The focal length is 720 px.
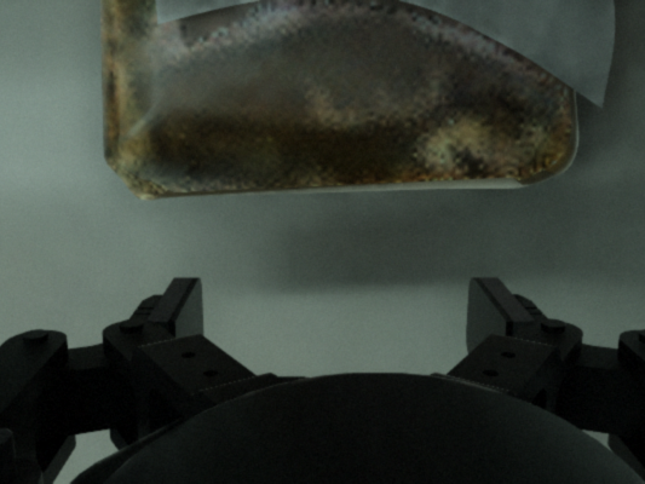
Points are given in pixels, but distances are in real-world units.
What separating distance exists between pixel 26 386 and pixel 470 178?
0.12 m

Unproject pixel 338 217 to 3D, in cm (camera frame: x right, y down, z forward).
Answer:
(0.5, -0.8, 22.9)

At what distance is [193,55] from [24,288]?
0.343 feet

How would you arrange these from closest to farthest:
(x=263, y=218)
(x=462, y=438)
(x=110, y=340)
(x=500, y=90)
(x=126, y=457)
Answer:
(x=462, y=438), (x=126, y=457), (x=110, y=340), (x=500, y=90), (x=263, y=218)

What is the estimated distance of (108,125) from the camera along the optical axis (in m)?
0.19

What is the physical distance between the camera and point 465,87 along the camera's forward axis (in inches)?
7.16

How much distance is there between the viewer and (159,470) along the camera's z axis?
0.06 meters

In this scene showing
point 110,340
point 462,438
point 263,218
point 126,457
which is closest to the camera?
point 462,438

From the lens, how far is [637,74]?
8.65 inches

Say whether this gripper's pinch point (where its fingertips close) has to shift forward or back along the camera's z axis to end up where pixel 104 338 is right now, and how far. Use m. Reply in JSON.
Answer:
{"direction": "back", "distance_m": 0.052}

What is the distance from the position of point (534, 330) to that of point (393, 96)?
0.07 meters

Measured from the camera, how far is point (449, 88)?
0.597 feet

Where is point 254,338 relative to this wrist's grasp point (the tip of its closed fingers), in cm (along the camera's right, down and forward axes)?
(-2.6, 1.3, 3.9)

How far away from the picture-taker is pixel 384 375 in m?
0.07

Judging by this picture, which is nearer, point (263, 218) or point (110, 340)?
point (110, 340)

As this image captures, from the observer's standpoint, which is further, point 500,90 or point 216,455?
point 500,90

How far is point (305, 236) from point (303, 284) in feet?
0.05

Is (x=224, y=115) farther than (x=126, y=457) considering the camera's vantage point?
Yes

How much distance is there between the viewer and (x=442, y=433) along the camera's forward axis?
0.195 ft

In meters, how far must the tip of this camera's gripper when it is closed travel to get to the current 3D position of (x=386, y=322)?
0.04

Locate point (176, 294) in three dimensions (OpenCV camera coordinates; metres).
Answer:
(-0.036, 0.013, 0.177)

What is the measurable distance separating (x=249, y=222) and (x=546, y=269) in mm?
97

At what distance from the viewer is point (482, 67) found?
18.1 centimetres

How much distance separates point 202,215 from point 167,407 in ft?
0.34

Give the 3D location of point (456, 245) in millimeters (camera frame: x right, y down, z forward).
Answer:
(43, 1, 232)

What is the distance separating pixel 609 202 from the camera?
229mm

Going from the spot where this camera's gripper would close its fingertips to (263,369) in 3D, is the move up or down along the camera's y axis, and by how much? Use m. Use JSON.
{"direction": "down", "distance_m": 0.024}
